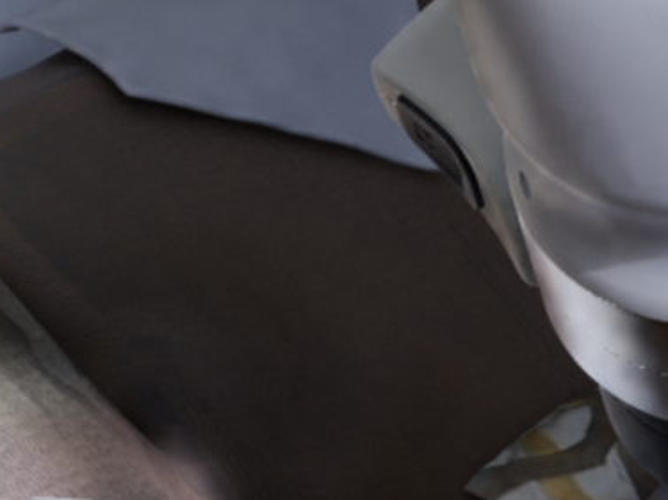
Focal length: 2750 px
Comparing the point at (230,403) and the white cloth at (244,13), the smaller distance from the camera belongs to the point at (230,403).
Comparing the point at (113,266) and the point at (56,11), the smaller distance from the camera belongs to the point at (113,266).
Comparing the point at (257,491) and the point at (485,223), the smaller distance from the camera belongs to the point at (257,491).
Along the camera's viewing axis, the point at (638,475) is 1.40 metres out.
